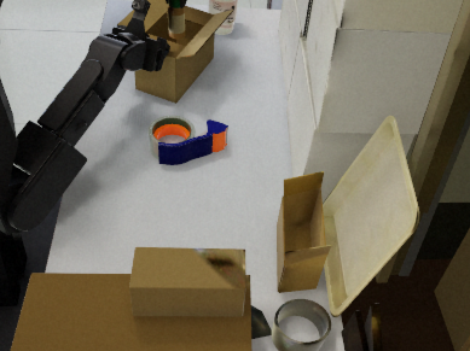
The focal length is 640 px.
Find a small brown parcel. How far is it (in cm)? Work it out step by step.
Position in the image: (181, 280)
Opposite edges: (130, 281), (246, 282)
Apparent size = √((246 − 130)² + (282 − 281)²) = 116 px
Actual size ≈ 16.0 cm
Distance from the camera = focal length × actual size ÷ apparent size = 640 × 16.0 ÷ 116 = 88.3 cm
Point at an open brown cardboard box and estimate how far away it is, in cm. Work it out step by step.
Position in the image: (295, 244)
Opposite edges: (304, 175), (304, 290)
Apparent size = 290 − 175 = 115 px
Actual size ≈ 20.5 cm
Distance from the camera = focal length × actual size ÷ apparent size = 640 × 20.5 ÷ 115 = 114.1 cm
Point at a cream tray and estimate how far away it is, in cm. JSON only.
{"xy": [352, 212], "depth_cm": 117.4}
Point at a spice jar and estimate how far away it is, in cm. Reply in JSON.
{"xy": [178, 24], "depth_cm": 141.5}
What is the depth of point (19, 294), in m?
1.62
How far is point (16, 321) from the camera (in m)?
1.56
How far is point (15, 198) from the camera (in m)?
1.07
